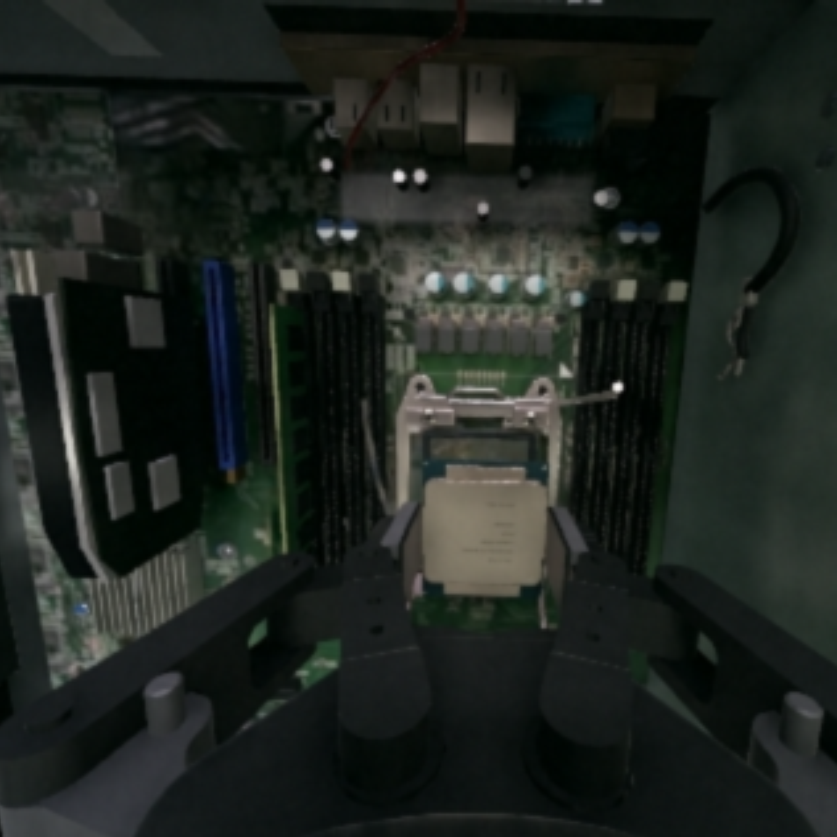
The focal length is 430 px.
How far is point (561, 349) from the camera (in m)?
0.193
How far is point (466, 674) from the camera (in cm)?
7.3
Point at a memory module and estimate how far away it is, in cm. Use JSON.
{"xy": [289, 368], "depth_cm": 17.1}
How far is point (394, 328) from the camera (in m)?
0.191
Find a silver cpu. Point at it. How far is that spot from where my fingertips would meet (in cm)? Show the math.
Where the fingertips would meet: pixel (483, 537), depth ≈ 15.3 cm
Silver cpu: pixel (505, 513), depth ≈ 15.1 cm
Forward = object depth - fingertip depth = 15.1 - 15.3 = -0.2 cm
Right of the fingertips ≈ 0.8 cm
Down from the fingertips ≈ -0.8 cm
Total distance = √(forward² + right² + down²) = √((-0.2)² + 0.8² + (-0.8)²) = 1.1 cm
